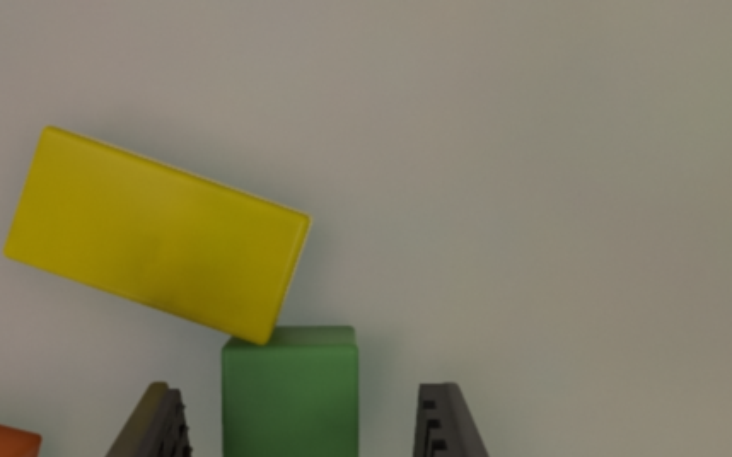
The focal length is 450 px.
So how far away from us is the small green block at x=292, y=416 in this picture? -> About 9.2 centimeters.
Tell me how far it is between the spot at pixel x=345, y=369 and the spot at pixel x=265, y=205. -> About 3.8 centimeters.
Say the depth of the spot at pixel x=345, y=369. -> About 9.3 centimeters.
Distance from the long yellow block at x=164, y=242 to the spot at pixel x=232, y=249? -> About 1.4 centimeters.
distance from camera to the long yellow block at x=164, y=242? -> About 8.8 centimeters.
